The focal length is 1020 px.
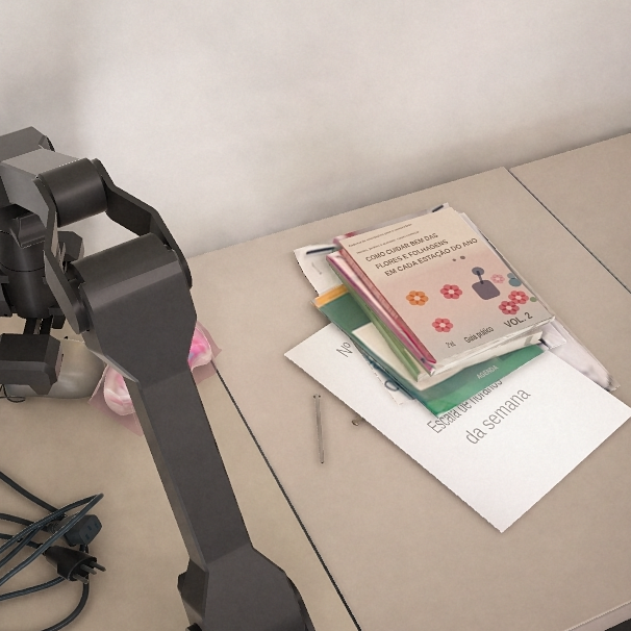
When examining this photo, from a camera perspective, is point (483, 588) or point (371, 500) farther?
point (371, 500)

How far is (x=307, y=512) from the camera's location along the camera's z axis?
95.7 centimetres

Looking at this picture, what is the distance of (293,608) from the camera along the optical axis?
2.396ft

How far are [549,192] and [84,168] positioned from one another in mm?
766

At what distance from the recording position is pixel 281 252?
1218mm

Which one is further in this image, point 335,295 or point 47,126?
point 335,295

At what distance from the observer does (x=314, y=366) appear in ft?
3.540

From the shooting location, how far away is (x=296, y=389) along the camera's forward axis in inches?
41.92

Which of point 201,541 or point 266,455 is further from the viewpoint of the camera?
point 266,455

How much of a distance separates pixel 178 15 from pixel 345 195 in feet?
1.143

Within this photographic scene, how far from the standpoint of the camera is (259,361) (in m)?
1.092

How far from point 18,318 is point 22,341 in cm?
20.3

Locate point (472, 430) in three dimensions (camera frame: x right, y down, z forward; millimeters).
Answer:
(157, 115, 1024)

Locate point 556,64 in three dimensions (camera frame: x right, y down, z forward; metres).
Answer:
(0.300, -0.313, 1.283)

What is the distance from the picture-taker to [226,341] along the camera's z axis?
1112 mm

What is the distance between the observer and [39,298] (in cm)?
94.7

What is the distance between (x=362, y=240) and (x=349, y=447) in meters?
0.274
